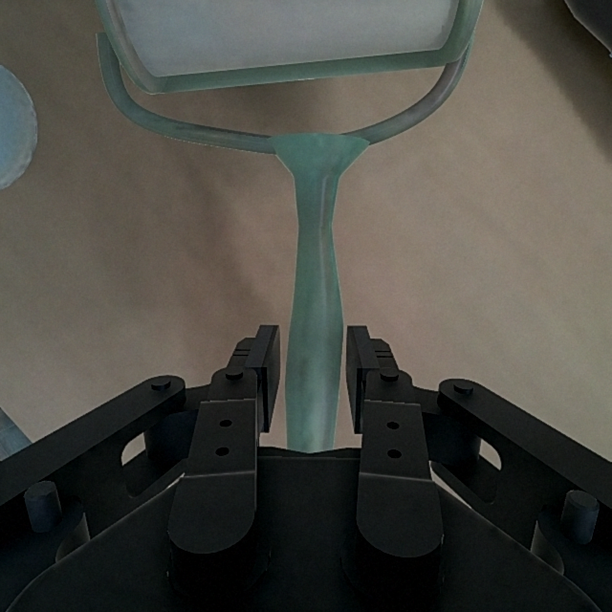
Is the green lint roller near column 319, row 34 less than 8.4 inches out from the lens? yes
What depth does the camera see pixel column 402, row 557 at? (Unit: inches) about 2.2 inches
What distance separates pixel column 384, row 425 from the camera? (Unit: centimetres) about 8.8 centimetres
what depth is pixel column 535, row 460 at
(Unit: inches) about 3.4 inches
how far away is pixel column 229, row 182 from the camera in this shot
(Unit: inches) about 9.1 inches
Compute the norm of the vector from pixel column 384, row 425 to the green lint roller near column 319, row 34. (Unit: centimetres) about 10.7 centimetres
